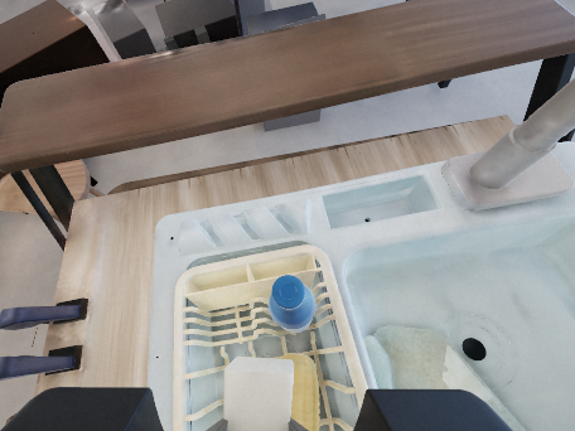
Find the distance between the blue clamp located at <59, 316> and the yellow dish rack located at <199, 289>. Answer in mm.
170
What depth does the camera see pixel <560, 385> at (mm)?
225
How far is the yellow dish rack located at <199, 289> from me, looking through this camera (mm)?
224
From where this photo was taken, how far away is the blue bottle located at <298, 300> (mm)?
127
depth of the blue clamp located at <59, 316>
Answer in mm.
242
Pixel <9, 280> or pixel <397, 257>: which one is farther away from the camera?
pixel <9, 280>
In this image, which is closer: pixel <262, 91> or pixel <175, 37>?
pixel <262, 91>
distance camera pixel <49, 291>
Answer in mm.
955
